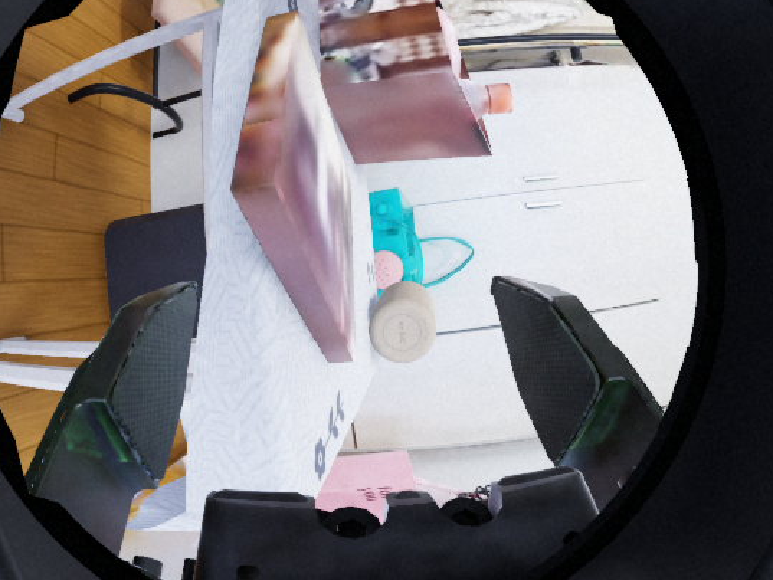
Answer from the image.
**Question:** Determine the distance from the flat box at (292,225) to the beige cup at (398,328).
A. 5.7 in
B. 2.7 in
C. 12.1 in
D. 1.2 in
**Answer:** C

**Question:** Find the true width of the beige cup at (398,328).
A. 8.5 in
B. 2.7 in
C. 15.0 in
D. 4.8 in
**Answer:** B

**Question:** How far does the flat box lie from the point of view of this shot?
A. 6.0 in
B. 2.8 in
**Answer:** A

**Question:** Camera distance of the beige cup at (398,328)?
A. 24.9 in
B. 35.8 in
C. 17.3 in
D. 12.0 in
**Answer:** C

